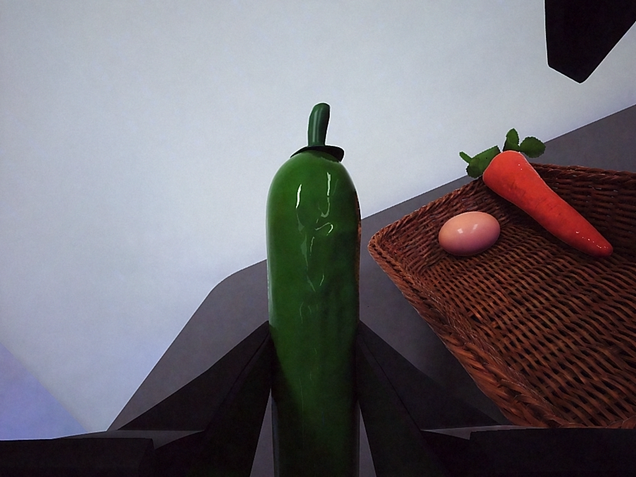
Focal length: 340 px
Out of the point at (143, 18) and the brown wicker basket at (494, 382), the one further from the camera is the point at (143, 18).
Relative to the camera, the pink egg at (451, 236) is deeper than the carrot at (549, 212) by 47 mm.
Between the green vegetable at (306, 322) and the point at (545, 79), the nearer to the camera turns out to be the green vegetable at (306, 322).
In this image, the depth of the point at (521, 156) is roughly 335 mm.
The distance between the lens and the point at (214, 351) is 460 mm.
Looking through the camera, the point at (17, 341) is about 917 mm away.
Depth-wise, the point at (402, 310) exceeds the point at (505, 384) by 189 mm.
